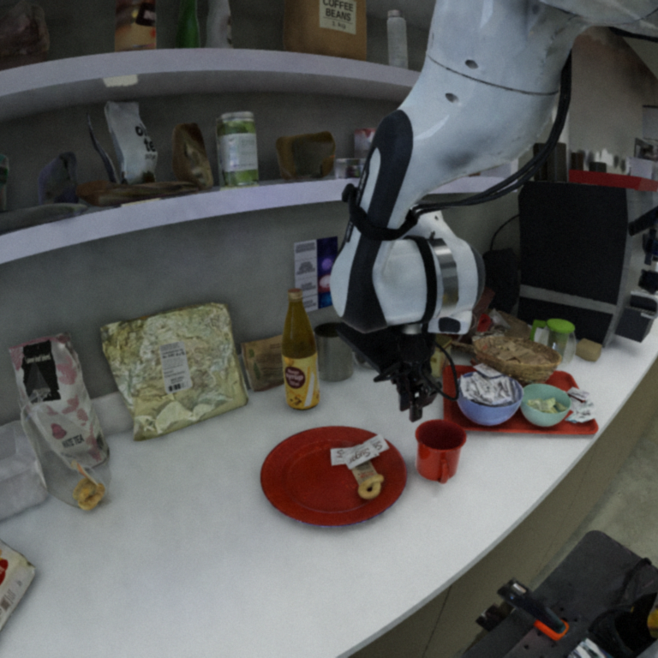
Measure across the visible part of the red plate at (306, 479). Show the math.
Real size ≈ 25.5 cm
Edges: (260, 476), (406, 476)
Size in the image = 406 - 260 = 146 px
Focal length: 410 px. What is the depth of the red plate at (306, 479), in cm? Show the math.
Distance from the camera = focal length · real size / size in the image = 410 · 25.5 / 146 = 71.6 cm
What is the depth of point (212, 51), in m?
0.516
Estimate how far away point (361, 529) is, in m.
0.585
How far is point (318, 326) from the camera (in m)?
1.025
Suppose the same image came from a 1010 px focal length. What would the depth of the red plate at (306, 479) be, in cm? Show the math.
Distance from the camera = focal length · real size / size in the image = 1010 · 25.5 / 146 = 176.4 cm
